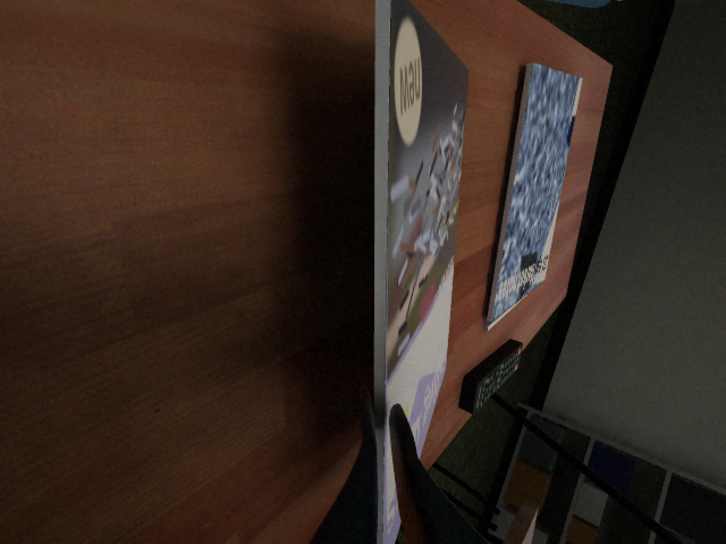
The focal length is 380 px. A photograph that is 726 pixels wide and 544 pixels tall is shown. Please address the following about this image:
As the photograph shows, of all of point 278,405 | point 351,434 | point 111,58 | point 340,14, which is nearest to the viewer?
point 111,58

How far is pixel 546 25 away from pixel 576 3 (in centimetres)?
59.0

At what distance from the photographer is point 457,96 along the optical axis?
0.785 feet

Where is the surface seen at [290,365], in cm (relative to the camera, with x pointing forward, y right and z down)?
(20.8, -3.9, 5.1)

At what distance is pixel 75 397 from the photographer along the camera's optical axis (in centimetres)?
13.0

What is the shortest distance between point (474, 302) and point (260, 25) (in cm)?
32.8

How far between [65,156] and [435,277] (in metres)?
0.188

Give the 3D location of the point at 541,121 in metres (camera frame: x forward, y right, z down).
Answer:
(0.403, 0.189, -0.159)

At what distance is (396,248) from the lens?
0.143 metres

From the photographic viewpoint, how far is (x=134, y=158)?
0.127m

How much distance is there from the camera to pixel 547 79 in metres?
0.387

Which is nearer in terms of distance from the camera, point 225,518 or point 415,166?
point 415,166

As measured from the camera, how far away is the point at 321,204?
0.199 meters

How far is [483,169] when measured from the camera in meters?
0.347

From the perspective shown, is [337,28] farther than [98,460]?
Yes

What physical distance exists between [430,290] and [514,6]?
0.875 feet

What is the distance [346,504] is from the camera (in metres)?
0.099
